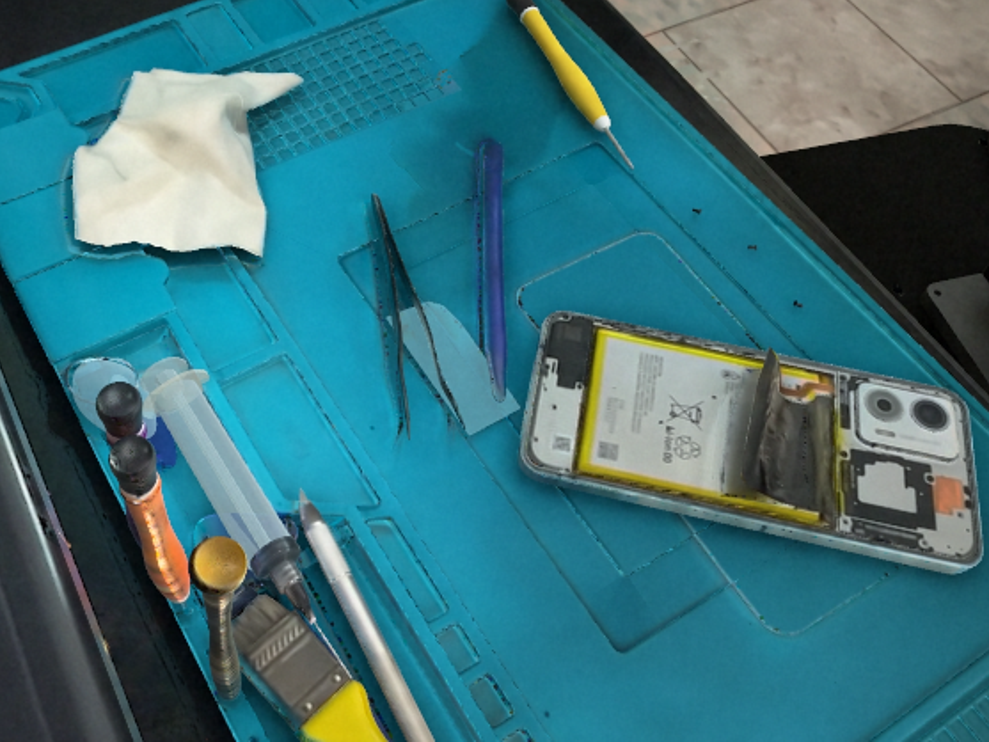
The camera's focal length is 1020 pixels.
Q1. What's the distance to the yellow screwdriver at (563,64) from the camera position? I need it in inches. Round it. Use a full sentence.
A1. In camera coordinates, the yellow screwdriver at (563,64) has a depth of 19 in.

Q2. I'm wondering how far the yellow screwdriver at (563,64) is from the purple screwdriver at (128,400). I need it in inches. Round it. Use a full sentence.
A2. As the crow flies, the purple screwdriver at (128,400) to the yellow screwdriver at (563,64) is 13 in.

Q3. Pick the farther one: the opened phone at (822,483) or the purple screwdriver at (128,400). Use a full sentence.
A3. Between the opened phone at (822,483) and the purple screwdriver at (128,400), the object deeper in the scene is the opened phone.

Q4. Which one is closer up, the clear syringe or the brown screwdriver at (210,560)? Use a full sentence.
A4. The nearer to the camera, of the clear syringe and the brown screwdriver at (210,560), is the brown screwdriver.

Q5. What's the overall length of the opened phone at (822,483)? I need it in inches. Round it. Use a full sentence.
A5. A ruler laid along the opened phone at (822,483) would read about 6 in.

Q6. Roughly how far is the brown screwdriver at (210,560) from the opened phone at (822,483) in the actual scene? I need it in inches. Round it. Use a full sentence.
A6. In the real scene, the brown screwdriver at (210,560) and the opened phone at (822,483) are separated by 9 in, point to point.

